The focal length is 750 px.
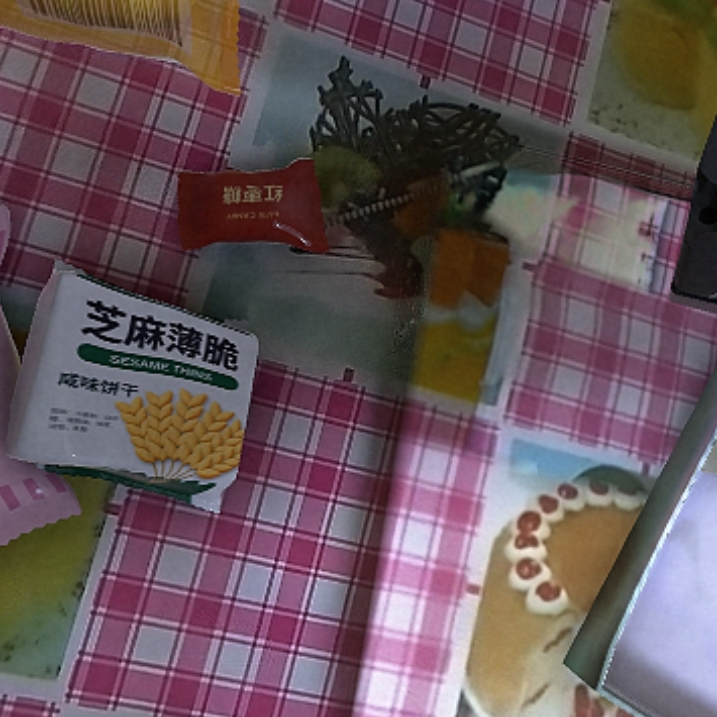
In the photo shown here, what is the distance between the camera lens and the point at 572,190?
1.004 feet

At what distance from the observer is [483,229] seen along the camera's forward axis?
298 mm

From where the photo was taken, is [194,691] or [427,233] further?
[427,233]

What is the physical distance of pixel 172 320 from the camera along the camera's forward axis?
0.242 meters

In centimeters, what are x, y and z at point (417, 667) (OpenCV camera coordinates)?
(2.3, 11.3, 26.8)

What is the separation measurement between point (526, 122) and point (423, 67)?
0.154ft

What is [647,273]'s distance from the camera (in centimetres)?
30.5

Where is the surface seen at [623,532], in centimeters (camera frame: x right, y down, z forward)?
(10.6, 6.9, 28.7)

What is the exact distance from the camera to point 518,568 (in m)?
0.279

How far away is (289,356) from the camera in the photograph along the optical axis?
28.0cm

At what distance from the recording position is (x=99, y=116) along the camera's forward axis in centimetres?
28.4

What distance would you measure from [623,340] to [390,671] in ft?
0.517

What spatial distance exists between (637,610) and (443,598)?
7.8cm

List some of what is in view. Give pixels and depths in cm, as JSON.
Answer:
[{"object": "white cracker pack", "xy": [138, 417], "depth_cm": 23.2}, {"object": "small red candy pack", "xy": [263, 209], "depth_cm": 26.9}]

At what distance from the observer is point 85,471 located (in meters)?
0.244

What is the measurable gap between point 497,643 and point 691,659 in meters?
0.080
